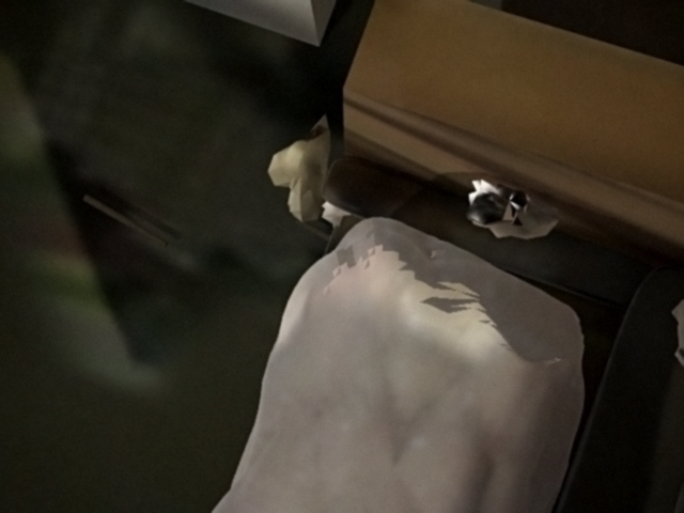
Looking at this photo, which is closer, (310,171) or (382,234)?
(382,234)

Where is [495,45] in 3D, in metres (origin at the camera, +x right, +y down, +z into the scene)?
(0.132, -0.181, 1.971)

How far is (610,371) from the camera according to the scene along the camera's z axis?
6.933 feet

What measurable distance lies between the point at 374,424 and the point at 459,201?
0.418 meters

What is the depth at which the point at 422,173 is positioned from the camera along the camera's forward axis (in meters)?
2.172

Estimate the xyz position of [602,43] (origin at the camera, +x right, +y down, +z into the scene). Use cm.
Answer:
(22.4, -18.3, 196.9)

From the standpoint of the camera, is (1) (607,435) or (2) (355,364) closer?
(2) (355,364)

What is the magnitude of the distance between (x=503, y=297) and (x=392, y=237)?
105 mm

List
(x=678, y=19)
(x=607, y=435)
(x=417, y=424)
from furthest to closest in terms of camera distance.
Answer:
1. (x=678, y=19)
2. (x=607, y=435)
3. (x=417, y=424)

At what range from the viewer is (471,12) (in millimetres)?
1976

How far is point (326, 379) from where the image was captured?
185.8cm

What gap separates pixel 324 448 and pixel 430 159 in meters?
0.393

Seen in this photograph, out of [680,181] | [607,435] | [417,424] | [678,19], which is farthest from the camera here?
[678,19]

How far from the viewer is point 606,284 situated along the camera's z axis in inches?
84.98

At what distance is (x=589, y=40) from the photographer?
197.0 centimetres

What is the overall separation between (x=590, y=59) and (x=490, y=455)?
0.370m

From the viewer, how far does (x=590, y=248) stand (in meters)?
2.164

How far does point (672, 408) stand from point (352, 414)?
410mm

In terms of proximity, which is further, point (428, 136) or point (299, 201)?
point (299, 201)

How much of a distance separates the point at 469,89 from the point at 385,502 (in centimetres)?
38.6

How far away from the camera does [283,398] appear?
1.904 metres

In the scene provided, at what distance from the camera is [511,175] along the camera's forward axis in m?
2.061

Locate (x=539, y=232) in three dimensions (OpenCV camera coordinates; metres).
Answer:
(0.182, -0.022, 2.116)
